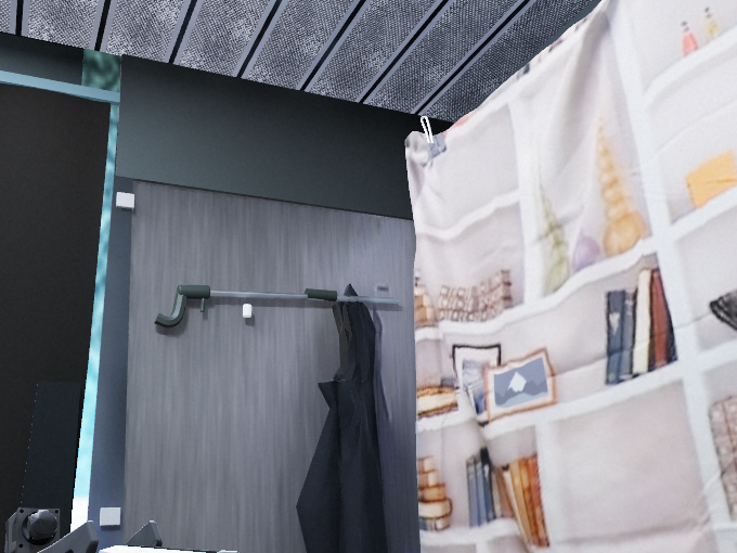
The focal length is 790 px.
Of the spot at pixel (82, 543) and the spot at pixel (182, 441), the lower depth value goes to the spot at pixel (82, 543).
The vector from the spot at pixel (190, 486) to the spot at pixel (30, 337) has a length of 2 feet.
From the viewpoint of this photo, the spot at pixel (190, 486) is 6 feet away.
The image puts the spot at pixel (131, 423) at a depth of 6 feet.
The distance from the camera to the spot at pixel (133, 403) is 6 feet.
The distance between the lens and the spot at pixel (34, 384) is 6 feet.
